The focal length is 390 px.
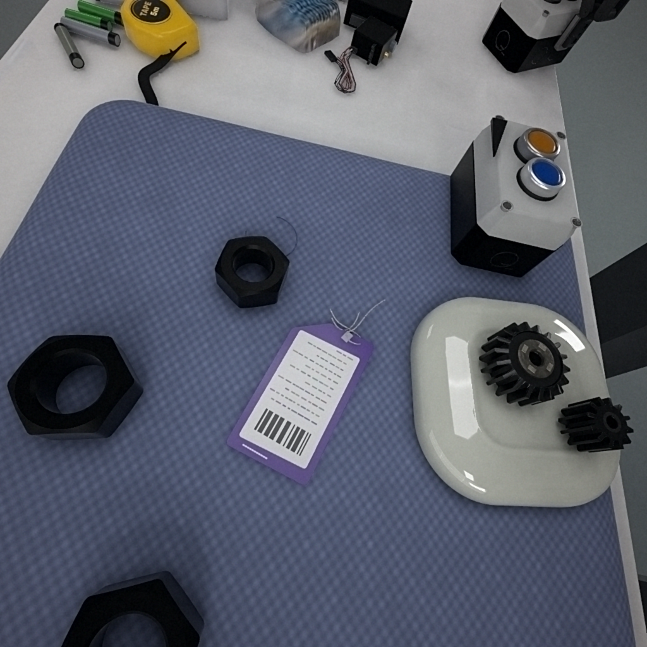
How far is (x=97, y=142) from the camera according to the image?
0.304m

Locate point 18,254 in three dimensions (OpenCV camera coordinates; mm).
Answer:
(-202, -45, 259)

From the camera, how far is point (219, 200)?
0.304 meters

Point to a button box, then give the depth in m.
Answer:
(488,192), 0.283 m

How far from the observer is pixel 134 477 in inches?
8.66

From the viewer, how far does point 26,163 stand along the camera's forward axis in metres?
0.317

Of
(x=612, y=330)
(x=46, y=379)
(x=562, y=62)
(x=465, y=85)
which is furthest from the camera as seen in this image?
(x=562, y=62)

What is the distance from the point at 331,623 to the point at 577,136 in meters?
2.027

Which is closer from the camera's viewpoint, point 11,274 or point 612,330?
point 11,274

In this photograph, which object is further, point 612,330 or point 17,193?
point 612,330

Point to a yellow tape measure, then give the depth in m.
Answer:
(160, 27), 0.368 m

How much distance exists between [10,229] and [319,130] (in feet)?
0.917

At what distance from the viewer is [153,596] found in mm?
179

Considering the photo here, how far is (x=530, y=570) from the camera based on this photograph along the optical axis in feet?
0.784

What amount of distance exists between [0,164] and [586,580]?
51.5cm

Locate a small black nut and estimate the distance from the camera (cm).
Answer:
(249,294), 25.3 cm

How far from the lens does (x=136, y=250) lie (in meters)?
0.274

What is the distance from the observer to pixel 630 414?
3.821 feet

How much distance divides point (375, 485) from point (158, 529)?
126mm

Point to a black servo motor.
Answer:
(382, 37)

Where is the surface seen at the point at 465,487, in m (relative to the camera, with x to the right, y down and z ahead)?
(0.087, 0.100, 0.238)
